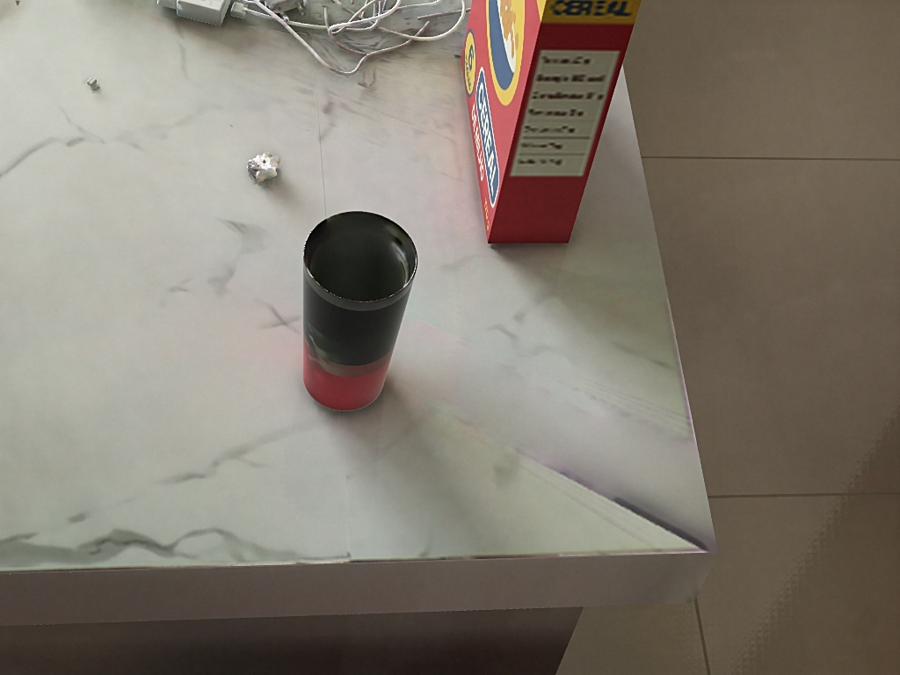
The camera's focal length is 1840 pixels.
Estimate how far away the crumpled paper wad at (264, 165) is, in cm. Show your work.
Actual size ≈ 2.9 cm
Endpoints: (247, 171), (280, 161)
Size in pixels = √((280 − 247)² + (171 − 161)²) = 34 px
Depth = focal length × actual size ÷ size in pixels = 1840 × 2.9 ÷ 34 = 156.9 cm
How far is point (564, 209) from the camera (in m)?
1.56
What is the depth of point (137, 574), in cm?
138.3
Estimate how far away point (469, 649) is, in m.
1.70
